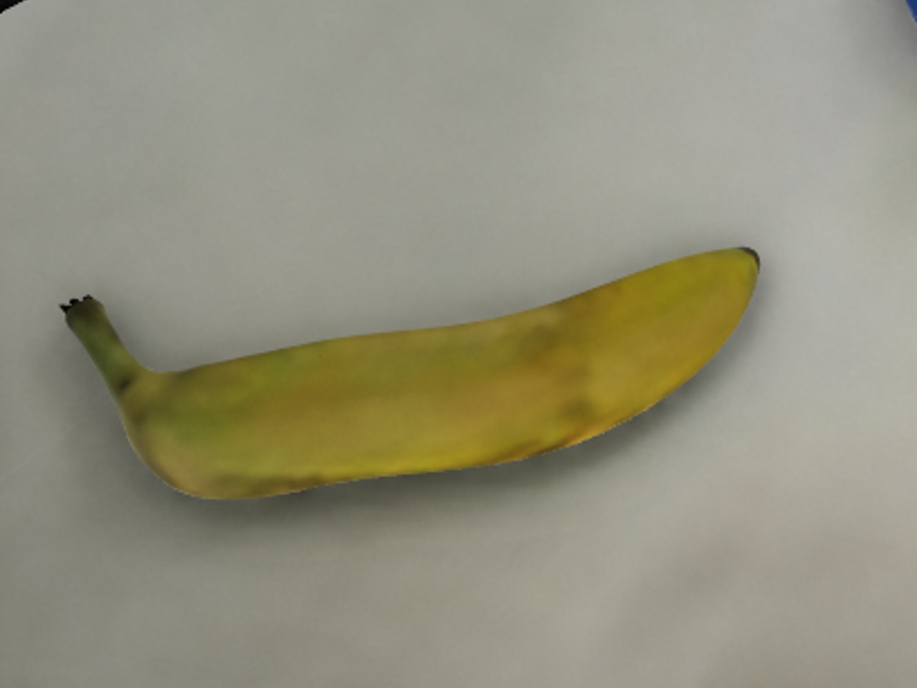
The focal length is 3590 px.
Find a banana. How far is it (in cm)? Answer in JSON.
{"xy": [291, 428], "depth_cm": 88.9}
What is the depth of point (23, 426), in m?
0.942
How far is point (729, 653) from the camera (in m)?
0.870
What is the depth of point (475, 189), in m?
0.963
